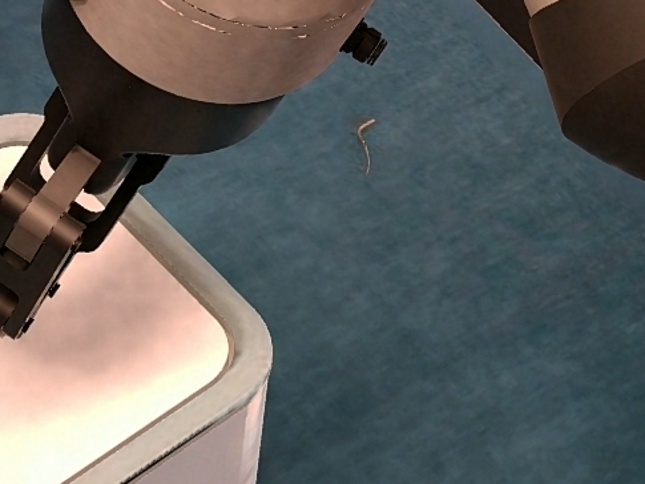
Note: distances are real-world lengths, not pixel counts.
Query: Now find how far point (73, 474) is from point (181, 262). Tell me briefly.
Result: 0.087 m
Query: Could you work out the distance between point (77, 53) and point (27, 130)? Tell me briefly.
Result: approx 0.189 m
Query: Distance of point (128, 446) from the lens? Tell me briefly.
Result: Close to 1.147 m.
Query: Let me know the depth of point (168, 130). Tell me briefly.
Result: 1.038 m from the camera.
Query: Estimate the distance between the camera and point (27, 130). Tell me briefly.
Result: 1.217 m from the camera.
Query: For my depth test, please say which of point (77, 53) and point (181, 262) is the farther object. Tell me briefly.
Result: Point (181, 262), it's more distant.
